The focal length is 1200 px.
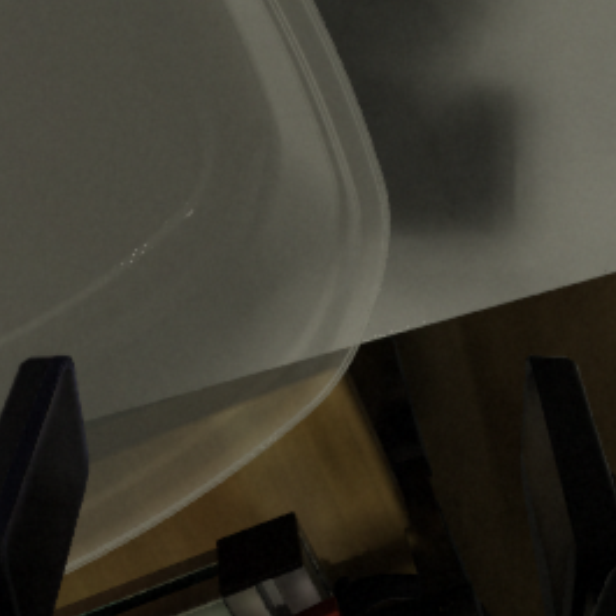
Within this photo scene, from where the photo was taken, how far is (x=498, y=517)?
152.1 cm

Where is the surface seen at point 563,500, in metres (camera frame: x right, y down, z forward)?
(0.028, 0.021, 0.133)

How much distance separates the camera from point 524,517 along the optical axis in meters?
1.526

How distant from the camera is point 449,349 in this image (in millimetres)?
1383

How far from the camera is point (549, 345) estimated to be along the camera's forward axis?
1396 millimetres

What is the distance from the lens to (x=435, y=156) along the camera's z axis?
0.249 metres

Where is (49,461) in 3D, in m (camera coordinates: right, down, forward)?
(-0.031, 0.019, 0.149)

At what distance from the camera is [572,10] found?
0.774 feet

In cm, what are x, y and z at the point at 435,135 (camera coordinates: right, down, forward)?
(2.7, -3.6, 24.7)

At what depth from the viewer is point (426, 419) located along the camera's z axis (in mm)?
1430

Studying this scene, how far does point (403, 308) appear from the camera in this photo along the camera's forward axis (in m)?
0.267

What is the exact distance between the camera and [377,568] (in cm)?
56.6
